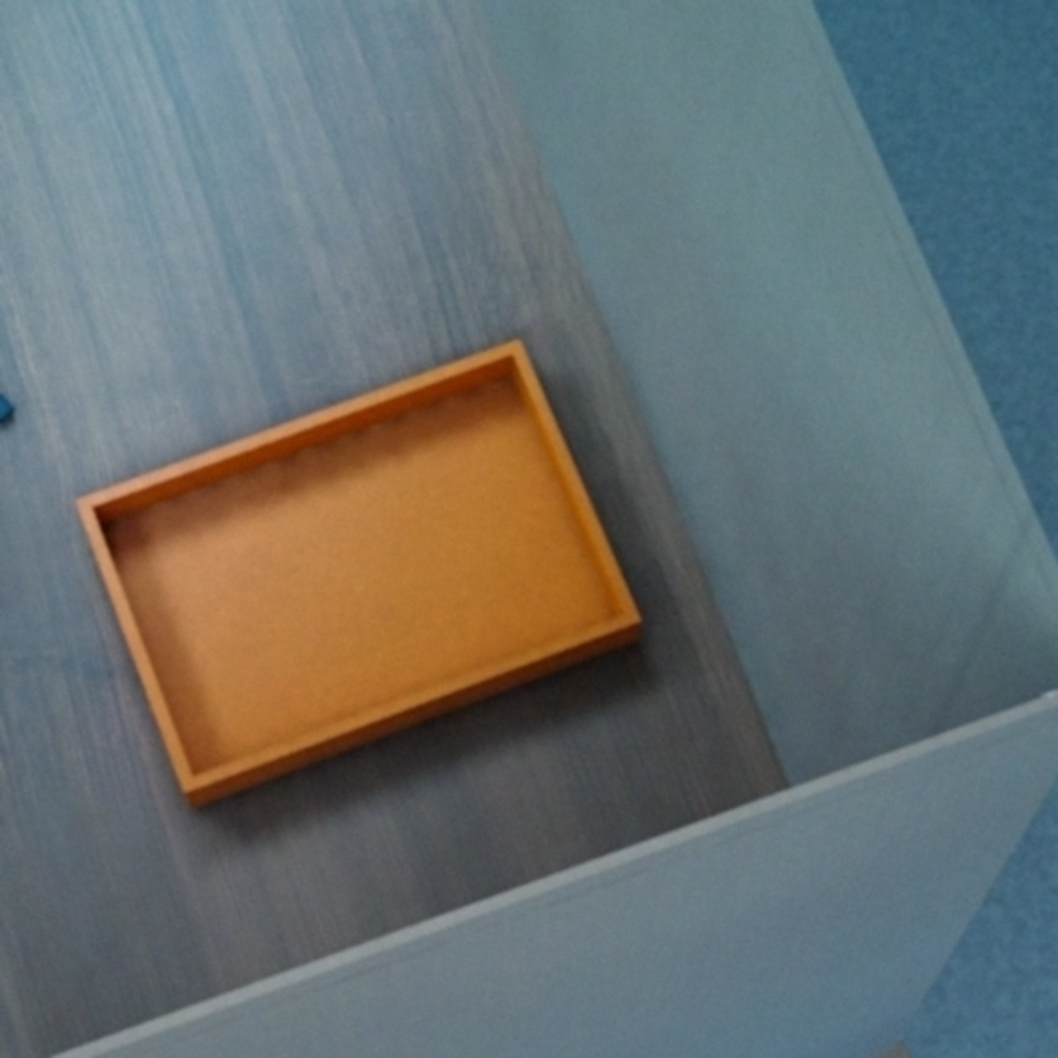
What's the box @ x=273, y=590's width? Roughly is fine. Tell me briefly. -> Close to 0.2 m.
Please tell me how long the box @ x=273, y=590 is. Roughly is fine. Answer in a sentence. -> I'd say 0.3 m.
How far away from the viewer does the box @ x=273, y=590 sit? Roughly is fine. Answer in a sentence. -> It's roughly 2.1 m from the lens.
